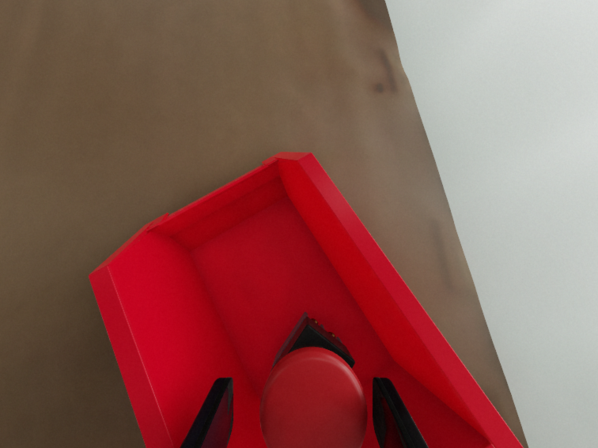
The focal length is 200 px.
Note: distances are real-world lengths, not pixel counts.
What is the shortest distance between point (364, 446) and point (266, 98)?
0.259 meters

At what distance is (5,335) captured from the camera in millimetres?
151

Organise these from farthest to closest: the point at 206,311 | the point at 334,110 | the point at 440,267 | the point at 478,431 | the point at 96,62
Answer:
the point at 96,62 > the point at 334,110 > the point at 440,267 > the point at 206,311 > the point at 478,431

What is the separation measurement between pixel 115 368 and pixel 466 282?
26.6cm

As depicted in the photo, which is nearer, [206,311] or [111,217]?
[206,311]

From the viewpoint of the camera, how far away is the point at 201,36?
8.68 inches

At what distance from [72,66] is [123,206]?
17.8 cm

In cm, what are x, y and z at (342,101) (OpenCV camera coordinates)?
(4.3, -12.0, 19.6)

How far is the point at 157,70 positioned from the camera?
0.210 metres

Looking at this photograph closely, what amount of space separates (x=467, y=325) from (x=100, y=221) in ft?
0.988

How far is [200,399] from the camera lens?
0.303 feet

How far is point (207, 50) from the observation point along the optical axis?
21.5 cm

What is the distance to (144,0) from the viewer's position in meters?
0.236

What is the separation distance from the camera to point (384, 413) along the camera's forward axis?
7.0cm

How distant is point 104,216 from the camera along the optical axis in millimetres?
172

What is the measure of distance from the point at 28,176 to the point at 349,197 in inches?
11.21

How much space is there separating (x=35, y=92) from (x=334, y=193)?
1.069 feet

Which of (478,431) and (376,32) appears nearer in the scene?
(478,431)

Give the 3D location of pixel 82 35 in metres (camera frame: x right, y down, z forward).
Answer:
(-0.238, -0.209, 0.224)

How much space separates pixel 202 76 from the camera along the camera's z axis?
0.207m

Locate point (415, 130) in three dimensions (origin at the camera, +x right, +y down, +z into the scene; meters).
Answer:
(0.112, -0.089, 0.190)

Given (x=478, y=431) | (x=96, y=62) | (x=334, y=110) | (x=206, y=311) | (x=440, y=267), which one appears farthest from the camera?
(x=96, y=62)
